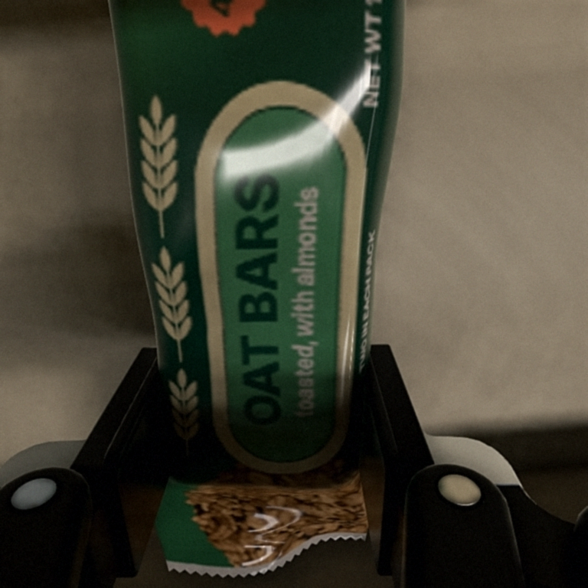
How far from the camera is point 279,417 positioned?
3.32 inches

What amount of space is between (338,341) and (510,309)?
0.079 m

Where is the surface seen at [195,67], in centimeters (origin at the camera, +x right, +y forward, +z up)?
(-1.3, 6.5, 3.0)

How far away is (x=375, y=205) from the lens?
74mm

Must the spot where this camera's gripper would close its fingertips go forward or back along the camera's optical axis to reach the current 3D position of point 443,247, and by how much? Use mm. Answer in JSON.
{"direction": "forward", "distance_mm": 26}

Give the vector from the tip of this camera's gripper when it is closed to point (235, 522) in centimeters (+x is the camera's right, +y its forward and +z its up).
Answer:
(-0.7, 0.0, -3.0)

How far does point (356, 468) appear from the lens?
95mm

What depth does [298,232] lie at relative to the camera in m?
0.072

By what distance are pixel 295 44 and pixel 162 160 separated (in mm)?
24

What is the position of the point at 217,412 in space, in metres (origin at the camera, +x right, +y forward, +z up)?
(-0.013, 0.085, -0.021)

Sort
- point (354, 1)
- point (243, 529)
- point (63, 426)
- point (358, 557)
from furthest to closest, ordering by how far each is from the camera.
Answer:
point (63, 426) → point (358, 557) → point (243, 529) → point (354, 1)

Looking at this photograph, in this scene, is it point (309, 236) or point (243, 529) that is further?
point (243, 529)

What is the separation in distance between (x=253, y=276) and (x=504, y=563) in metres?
0.049

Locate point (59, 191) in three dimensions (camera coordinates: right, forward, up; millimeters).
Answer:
(-61, 127, 27)

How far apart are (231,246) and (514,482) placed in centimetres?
5.2

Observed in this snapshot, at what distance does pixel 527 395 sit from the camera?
5.72 inches

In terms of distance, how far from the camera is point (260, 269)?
0.075 meters

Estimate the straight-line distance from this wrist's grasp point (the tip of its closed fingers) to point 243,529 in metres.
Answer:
0.033

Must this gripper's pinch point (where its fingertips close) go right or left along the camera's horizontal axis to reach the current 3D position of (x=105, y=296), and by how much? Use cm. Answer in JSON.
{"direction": "left", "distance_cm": 4.7}

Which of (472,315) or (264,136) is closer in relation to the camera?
(264,136)

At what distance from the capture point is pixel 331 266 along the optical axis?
74 mm

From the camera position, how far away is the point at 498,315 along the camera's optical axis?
138mm

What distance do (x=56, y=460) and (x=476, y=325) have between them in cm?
11.1

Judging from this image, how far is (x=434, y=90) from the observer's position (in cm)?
11.9

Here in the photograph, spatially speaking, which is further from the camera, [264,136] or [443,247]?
[443,247]

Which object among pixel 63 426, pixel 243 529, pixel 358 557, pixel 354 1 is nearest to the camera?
pixel 354 1

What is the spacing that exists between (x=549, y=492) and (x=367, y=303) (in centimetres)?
10.6
